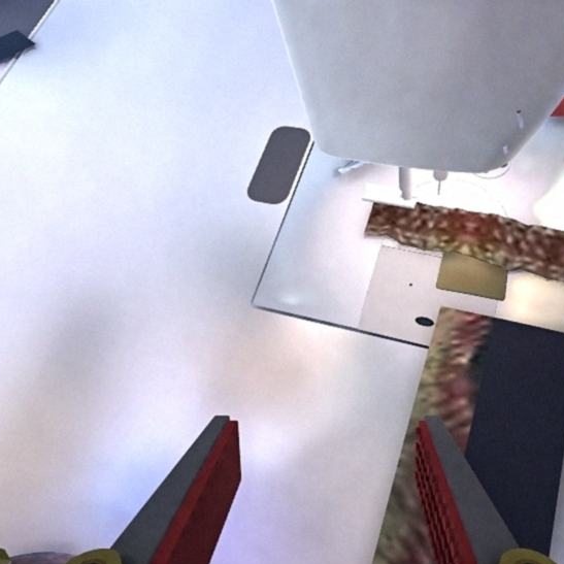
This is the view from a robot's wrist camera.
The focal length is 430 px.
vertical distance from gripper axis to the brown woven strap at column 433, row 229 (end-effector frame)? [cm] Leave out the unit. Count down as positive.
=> -6.4
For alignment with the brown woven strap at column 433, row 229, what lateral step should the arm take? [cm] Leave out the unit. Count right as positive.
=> +5.2
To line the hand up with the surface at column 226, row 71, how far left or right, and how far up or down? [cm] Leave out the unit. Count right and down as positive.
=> -7.6, -16.5
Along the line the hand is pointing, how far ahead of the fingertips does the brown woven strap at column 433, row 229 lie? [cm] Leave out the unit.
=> 10.0
